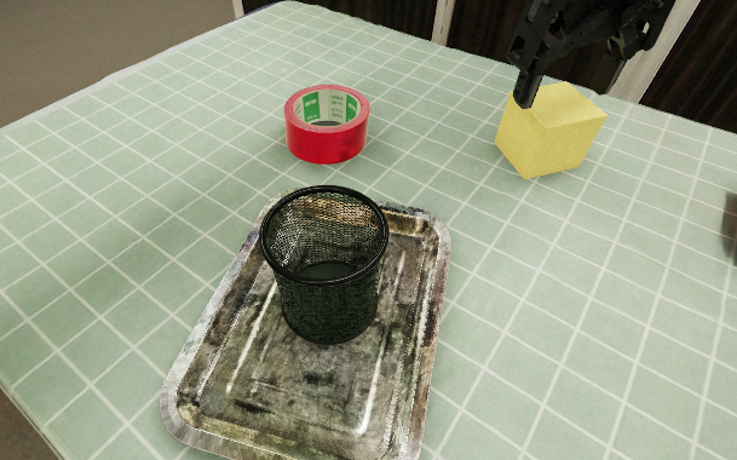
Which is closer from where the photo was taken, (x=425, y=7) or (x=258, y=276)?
(x=258, y=276)

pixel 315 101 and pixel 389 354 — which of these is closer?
pixel 389 354

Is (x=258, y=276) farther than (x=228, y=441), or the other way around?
(x=258, y=276)

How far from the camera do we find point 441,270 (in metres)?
0.362

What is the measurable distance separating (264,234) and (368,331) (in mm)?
123

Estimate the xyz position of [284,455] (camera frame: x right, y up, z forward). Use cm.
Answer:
(-5.5, -14.9, 25.9)

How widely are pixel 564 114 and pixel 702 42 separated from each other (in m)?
0.442

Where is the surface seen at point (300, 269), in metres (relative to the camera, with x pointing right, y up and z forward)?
(-0.062, -0.037, 0.367)

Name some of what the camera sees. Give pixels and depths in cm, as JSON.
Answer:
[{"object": "black mesh pen holder", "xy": [324, 299], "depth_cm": 27.7}, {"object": "red tape roll", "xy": [351, 133], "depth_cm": 46.2}, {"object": "yellow cube", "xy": [520, 132], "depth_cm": 46.1}, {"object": "silver tray", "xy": [264, 395], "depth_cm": 29.9}]

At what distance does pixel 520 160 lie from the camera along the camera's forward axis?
0.470 meters

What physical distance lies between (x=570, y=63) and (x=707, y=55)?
198 millimetres

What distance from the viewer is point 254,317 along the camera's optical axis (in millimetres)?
343

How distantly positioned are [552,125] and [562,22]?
91 mm

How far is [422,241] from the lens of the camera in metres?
0.404

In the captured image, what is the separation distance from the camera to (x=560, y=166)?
0.476 meters

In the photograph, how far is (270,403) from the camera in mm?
295

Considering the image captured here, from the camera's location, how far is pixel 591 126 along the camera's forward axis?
1.449ft

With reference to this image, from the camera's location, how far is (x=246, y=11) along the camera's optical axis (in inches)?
43.04
